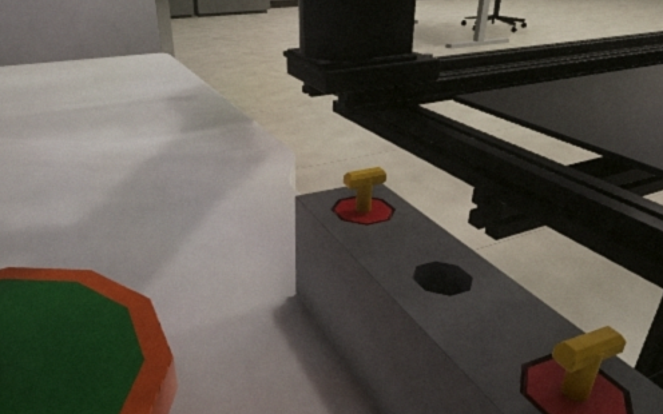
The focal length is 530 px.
### how much farther is the point at (317, 389) compared to the yellow handle near (559, 390)
5.6 cm

### closer one? the point at (62, 179) / the point at (313, 91)
the point at (62, 179)

### How far is it from the yellow handle near (559, 390) over to the point at (521, 95)?
42.2 cm

### The point at (588, 79) is how far from the camera?
55.1 cm

